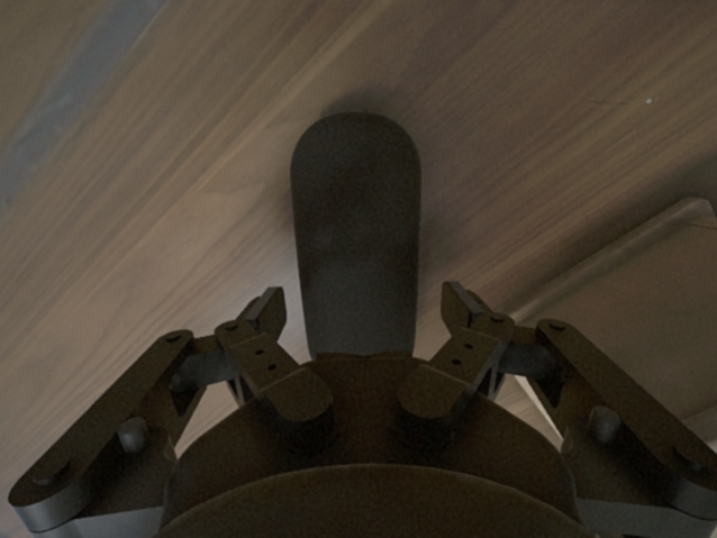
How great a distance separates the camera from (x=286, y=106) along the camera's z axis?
0.156 m

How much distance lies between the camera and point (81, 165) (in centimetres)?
16.8

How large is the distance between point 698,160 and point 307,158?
0.742 feet

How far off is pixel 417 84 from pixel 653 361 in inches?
6.89

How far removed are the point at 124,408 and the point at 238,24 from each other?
0.178 meters

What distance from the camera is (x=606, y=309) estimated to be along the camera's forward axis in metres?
0.156

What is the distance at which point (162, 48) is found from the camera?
0.148 metres

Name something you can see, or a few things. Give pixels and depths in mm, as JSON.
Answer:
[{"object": "black glasses case", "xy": [345, 244], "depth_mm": 144}]

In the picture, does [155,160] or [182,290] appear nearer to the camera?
[155,160]

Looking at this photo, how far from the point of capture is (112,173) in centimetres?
17.0

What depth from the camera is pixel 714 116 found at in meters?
0.155

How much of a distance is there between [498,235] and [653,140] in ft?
0.318

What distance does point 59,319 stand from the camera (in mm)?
205

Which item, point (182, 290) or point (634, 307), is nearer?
point (634, 307)

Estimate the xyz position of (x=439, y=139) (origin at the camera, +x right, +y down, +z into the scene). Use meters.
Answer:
(0.048, -0.075, 0.161)

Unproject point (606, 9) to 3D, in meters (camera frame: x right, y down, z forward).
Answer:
(0.125, -0.131, 0.140)

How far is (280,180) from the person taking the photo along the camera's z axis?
0.170m

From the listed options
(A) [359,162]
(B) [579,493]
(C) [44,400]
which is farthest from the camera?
(C) [44,400]
